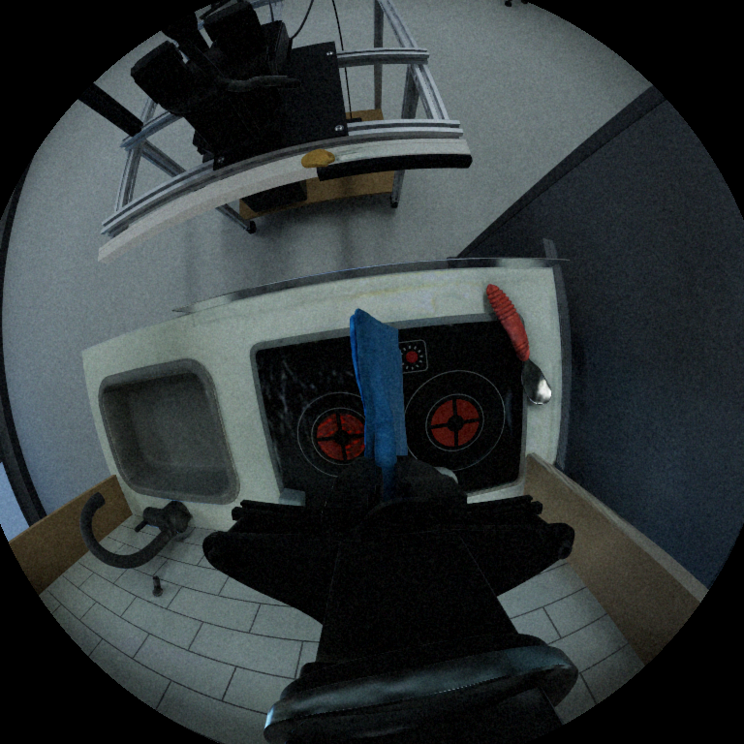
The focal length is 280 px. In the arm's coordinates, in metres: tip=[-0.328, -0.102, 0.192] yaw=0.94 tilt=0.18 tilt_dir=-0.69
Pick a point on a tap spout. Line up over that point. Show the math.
Tap spout: pixel (133, 563)
Where the gripper would land: (380, 403)
Gap right in the picture ≈ -0.274 m
Gap up in the picture ≈ -0.171 m
Picture right, in the arm's axes = (cos(yaw), sin(yaw)) = (cos(0.94), sin(0.94)) = (0.590, 0.808)
Picture up, in the arm's axes = (-sin(yaw), cos(yaw)) = (-0.808, 0.590)
Move = gap right × picture right + gap up × picture up = -0.274 × (0.590, 0.808) + (-0.171) × (-0.808, 0.590) = (-0.023, -0.322) m
Goal = tip + move = (-0.328, -0.102) + (-0.023, -0.322) = (-0.351, -0.424) m
Length of the move = √((-0.023)² + (-0.322)²) = 0.323 m
Lined up before the move (within 0.02 m)? 0.323 ≥ 0.02, so no
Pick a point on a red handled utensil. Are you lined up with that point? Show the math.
Red handled utensil: pixel (538, 394)
Where the gripper would land: (380, 403)
Gap right in the picture ≈ 0.168 m
Gap up in the picture ≈ 0.005 m
Picture right, in the arm's axes = (cos(yaw), sin(yaw)) = (cos(0.94), sin(0.94)) = (0.590, 0.808)
Picture up, in the arm's axes = (-sin(yaw), cos(yaw)) = (-0.808, 0.590)
Move = gap right × picture right + gap up × picture up = 0.168 × (0.590, 0.808) + 0.005 × (-0.808, 0.590) = (0.095, 0.139) m
Goal = tip + move = (-0.328, -0.102) + (0.095, 0.139) = (-0.233, 0.037) m
Length of the move = √(0.095² + 0.139²) = 0.168 m
Lined up (within 0.02 m)? 0.168 ≥ 0.02, so no
